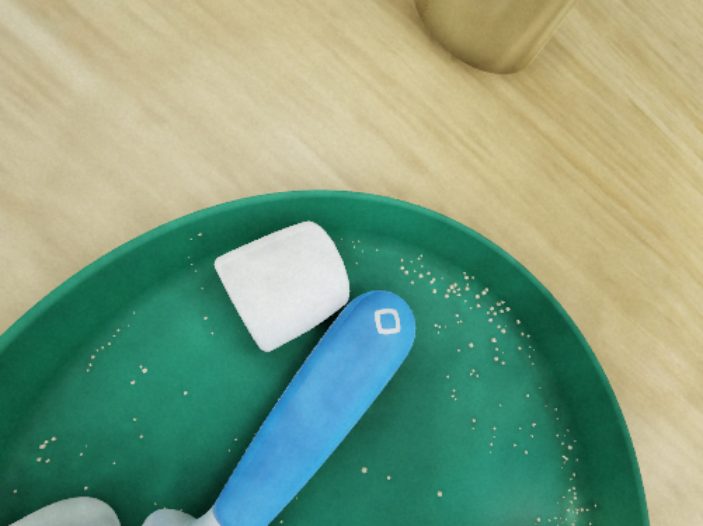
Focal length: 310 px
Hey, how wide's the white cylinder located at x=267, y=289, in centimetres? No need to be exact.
That'd be about 3 centimeters.
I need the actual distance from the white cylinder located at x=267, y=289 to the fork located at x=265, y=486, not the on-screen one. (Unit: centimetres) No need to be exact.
Roughly 5 centimeters.
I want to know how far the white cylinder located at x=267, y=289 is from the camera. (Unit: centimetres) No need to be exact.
It's roughly 8 centimeters from the lens.
